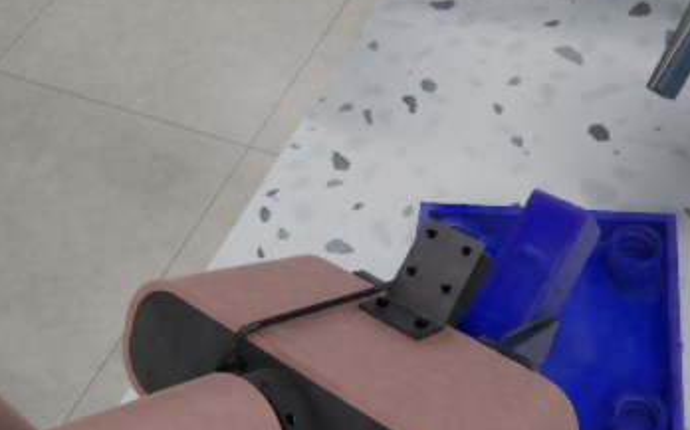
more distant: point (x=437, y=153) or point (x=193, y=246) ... point (x=193, y=246)
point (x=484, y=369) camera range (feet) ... 1.1
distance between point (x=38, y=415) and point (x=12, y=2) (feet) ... 3.3
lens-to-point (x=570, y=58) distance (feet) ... 2.3
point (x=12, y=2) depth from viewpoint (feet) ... 6.7
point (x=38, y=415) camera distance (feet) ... 4.8
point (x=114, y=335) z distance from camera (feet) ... 5.0
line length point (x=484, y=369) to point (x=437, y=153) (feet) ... 1.2
